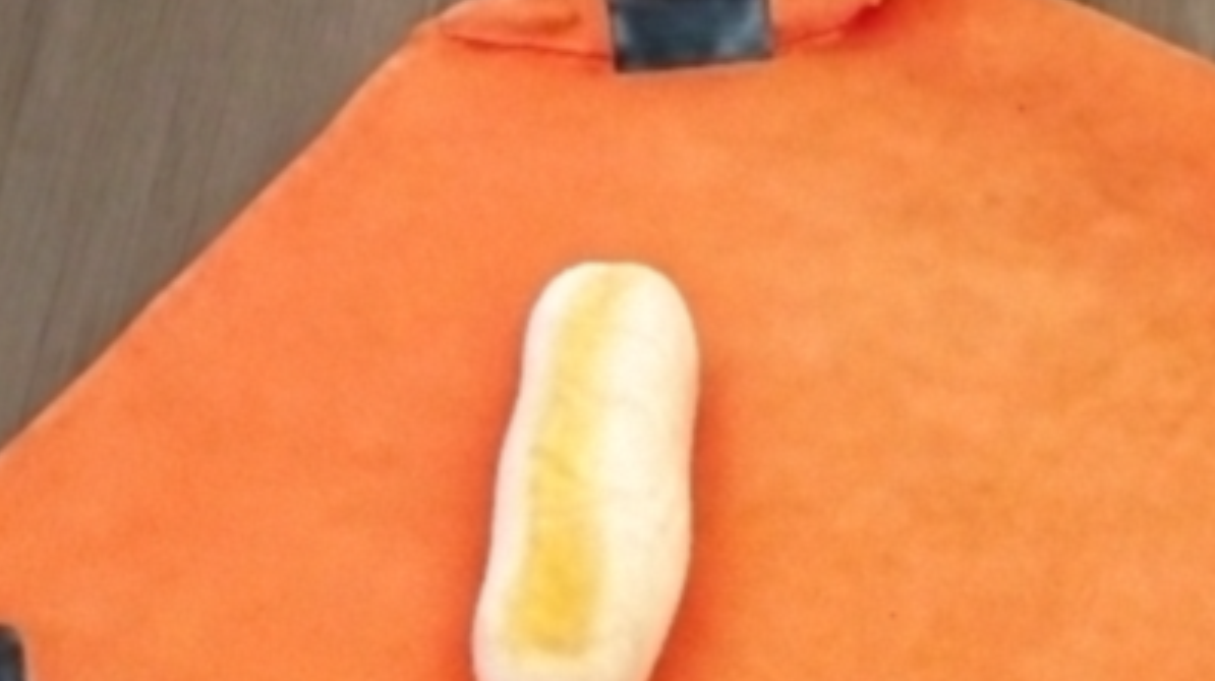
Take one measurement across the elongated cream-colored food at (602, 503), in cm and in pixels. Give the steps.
True size ≈ 3.4 cm
Edges: (495, 487), (689, 517)
Size in pixels = sqrt((689 - 495)^2 + (517 - 487)^2) = 196 px
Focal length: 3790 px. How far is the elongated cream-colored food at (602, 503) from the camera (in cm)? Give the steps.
Distance from the camera = focal length * true size / size in pixels = 3790 * 3.4 / 196 = 65.7 cm
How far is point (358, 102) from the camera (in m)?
0.729
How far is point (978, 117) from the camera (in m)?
0.724
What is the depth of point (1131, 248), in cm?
70.0
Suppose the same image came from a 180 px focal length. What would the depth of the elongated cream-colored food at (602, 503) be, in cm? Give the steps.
Distance from the camera = focal length * true size / size in pixels = 180 * 3.4 / 196 = 3.1 cm
